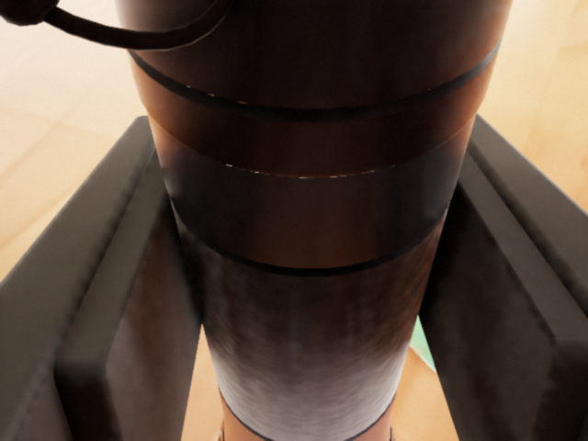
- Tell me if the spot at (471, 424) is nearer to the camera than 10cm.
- yes
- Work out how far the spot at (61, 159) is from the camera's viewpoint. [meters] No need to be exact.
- 0.30m
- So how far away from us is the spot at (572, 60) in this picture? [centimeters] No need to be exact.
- 34cm
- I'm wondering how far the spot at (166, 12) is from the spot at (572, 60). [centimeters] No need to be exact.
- 37cm
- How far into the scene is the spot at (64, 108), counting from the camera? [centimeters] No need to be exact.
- 34cm
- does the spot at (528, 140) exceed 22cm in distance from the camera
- yes
